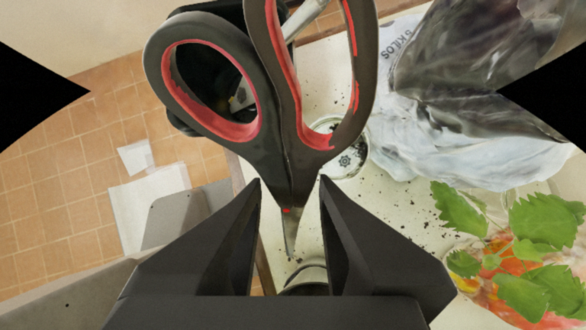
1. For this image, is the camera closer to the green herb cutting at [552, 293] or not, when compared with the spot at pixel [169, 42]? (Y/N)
N
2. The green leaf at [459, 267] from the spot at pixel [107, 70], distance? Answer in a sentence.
My estimate is 201.5 cm.
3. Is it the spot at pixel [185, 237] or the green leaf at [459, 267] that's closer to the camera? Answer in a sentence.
I'd say the spot at pixel [185, 237].
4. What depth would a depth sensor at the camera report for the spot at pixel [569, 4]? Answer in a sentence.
The depth is 9.1 cm.
